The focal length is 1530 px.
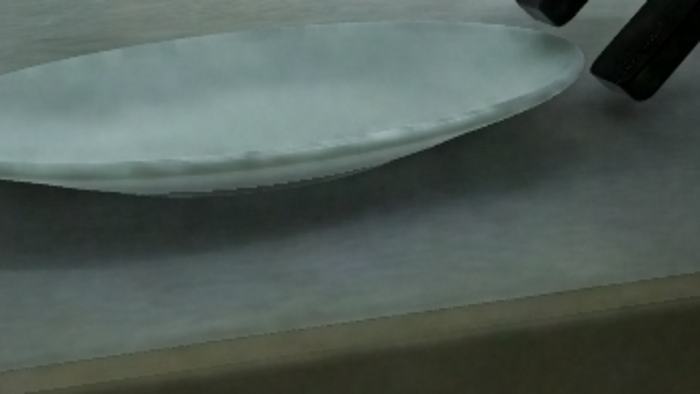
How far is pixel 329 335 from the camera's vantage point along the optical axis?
213mm

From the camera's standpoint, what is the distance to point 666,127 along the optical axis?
313 millimetres

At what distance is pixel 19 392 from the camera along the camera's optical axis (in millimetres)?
205

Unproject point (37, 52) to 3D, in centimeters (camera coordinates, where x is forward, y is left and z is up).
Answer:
(50.2, 10.2, 4.7)

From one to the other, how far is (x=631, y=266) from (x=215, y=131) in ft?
0.390

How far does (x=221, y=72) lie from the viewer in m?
0.370

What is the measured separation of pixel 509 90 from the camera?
30.8cm

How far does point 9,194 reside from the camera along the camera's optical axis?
0.312 m

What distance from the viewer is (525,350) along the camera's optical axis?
0.701 ft

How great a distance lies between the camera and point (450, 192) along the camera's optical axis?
11.02 inches

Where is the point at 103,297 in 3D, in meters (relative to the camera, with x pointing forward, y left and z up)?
(0.240, 0.039, -0.016)

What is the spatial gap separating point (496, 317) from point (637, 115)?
0.124 m

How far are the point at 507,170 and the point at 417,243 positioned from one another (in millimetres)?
47
